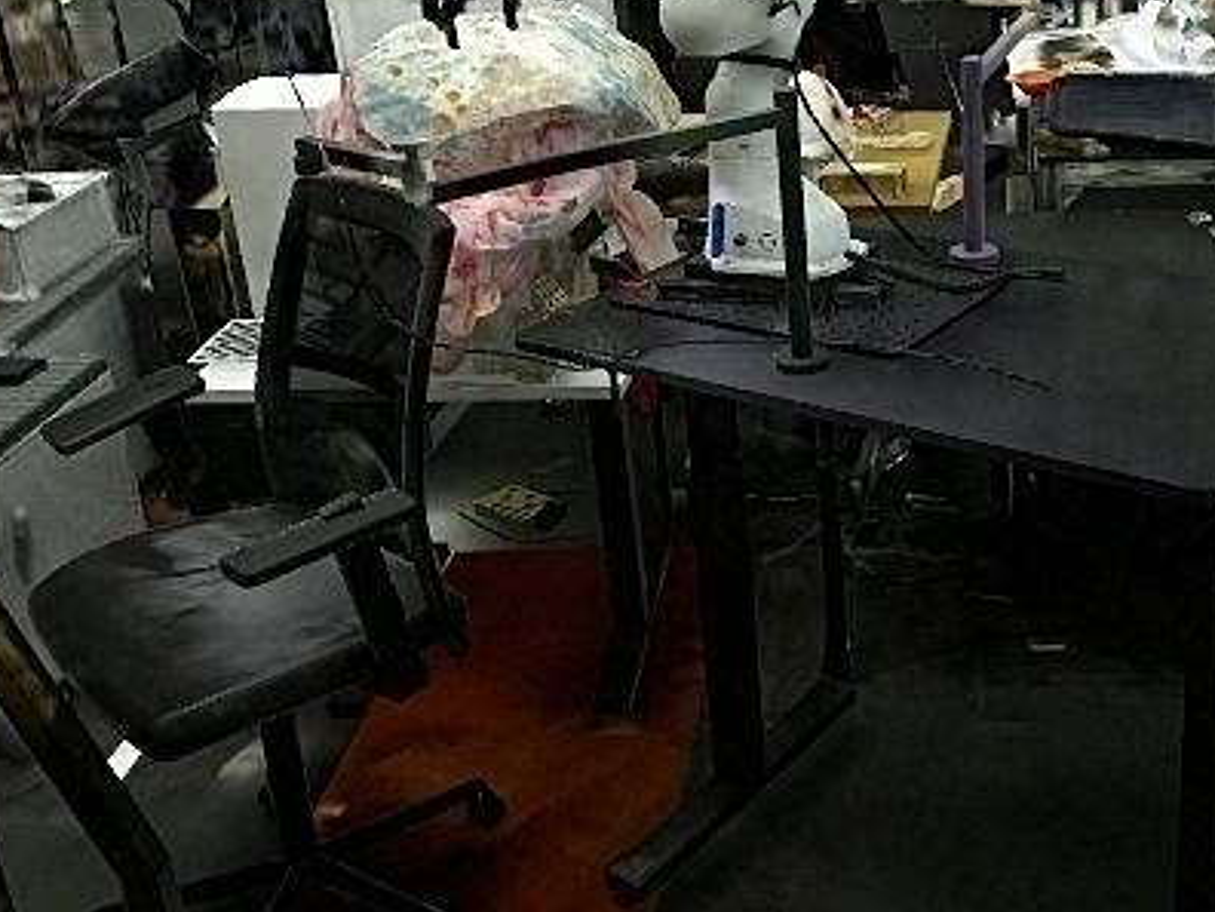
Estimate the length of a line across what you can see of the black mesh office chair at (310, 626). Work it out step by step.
Actual size ~ 54.3 cm
Edges: (46, 650), (469, 613)
Size in the image = sqrt((469 - 46)**2 + (650 - 613)**2) = 425 px
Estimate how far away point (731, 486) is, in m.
2.328
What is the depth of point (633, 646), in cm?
299.8
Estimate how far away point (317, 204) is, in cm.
225.9
